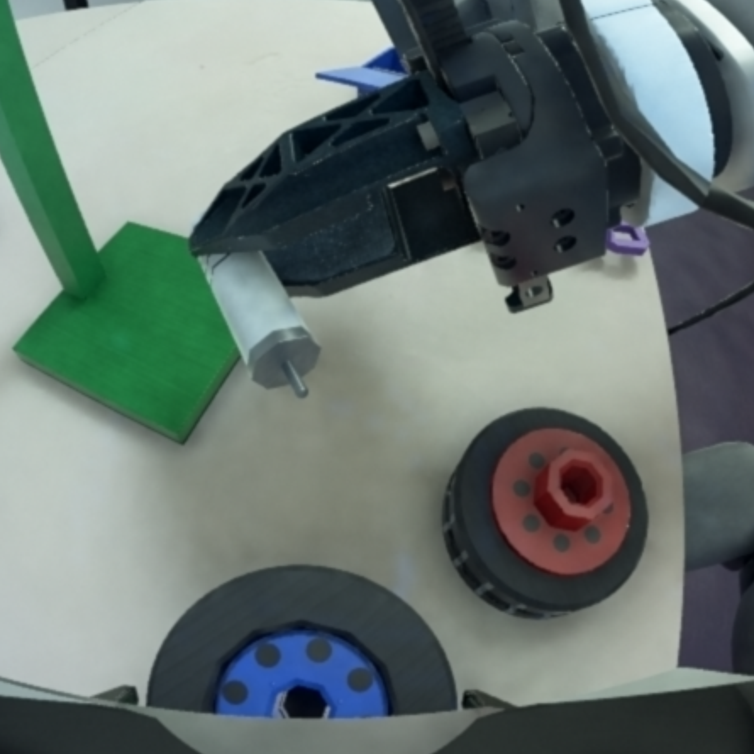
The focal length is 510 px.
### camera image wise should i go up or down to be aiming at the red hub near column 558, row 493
Up

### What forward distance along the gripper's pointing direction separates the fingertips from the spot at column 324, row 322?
12.4 cm

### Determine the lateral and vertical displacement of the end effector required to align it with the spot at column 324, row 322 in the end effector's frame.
Right 0.8 cm and up 8.6 cm

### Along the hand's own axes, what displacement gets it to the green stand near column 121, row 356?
Left 7.4 cm, up 7.4 cm and forward 10.1 cm

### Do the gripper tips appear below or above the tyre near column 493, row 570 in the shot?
Below

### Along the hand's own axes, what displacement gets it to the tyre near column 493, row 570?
Right 5.7 cm, up 1.8 cm and forward 3.4 cm

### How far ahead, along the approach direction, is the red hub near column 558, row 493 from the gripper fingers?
3.4 cm

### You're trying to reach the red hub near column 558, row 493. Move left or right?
Right

